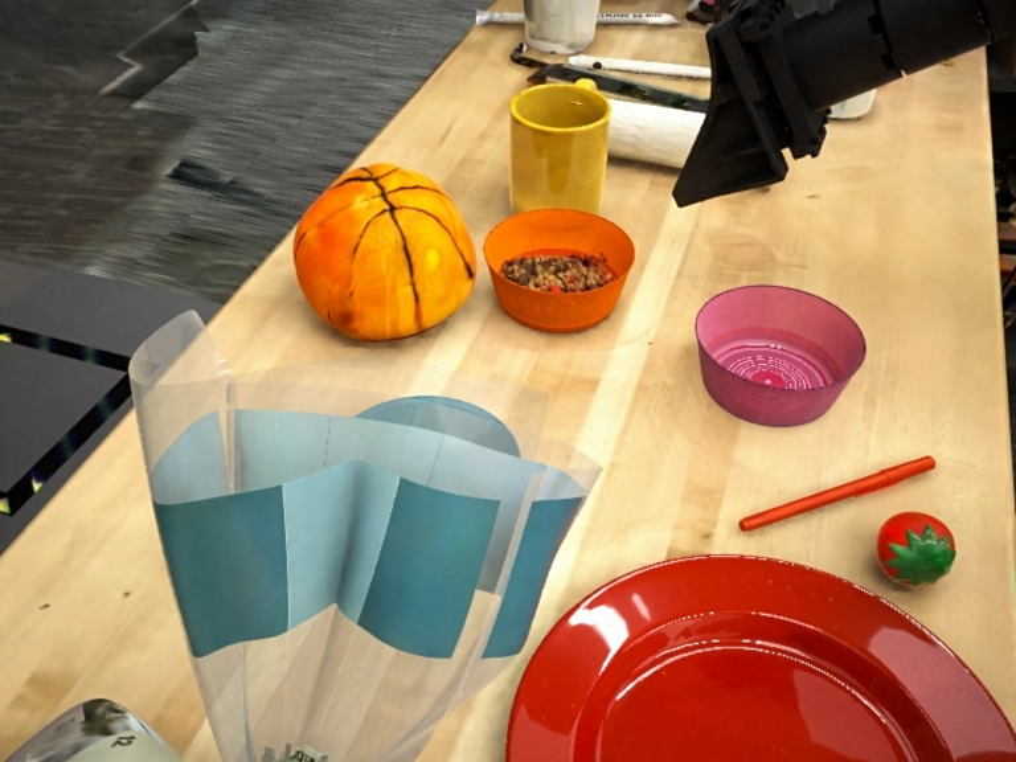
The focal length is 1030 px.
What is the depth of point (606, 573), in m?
0.63
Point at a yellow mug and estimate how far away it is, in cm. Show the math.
Location: (568, 177)
Edge pixels: (509, 146), (608, 146)
Apparent size = 608 − 509 = 99 px
Physical size ≈ 8.4 cm
Distance = focal length × physical size / apparent size = 1030 × 8.4 / 99 = 87.4 cm
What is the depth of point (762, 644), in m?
0.58
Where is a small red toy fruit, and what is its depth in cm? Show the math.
Location: (904, 537)
Edge pixels: (916, 512), (916, 587)
Apparent size = 587 − 512 = 75 px
Physical size ≈ 4.3 cm
Distance = focal length × physical size / apparent size = 1030 × 4.3 / 75 = 59.1 cm
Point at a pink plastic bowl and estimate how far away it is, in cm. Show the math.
Location: (746, 340)
Edge pixels: (698, 355), (864, 355)
Apparent size = 864 − 698 = 166 px
Physical size ≈ 11.8 cm
Distance = focal length × physical size / apparent size = 1030 × 11.8 / 166 = 73.2 cm
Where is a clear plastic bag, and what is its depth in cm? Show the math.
Location: (365, 611)
Edge pixels: (156, 524), (537, 609)
Apparent size = √((537 − 156)² + (609 − 524)²) = 390 px
Physical size ≈ 14.4 cm
Distance = focal length × physical size / apparent size = 1030 × 14.4 / 390 = 38.0 cm
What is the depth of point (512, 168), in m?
0.90
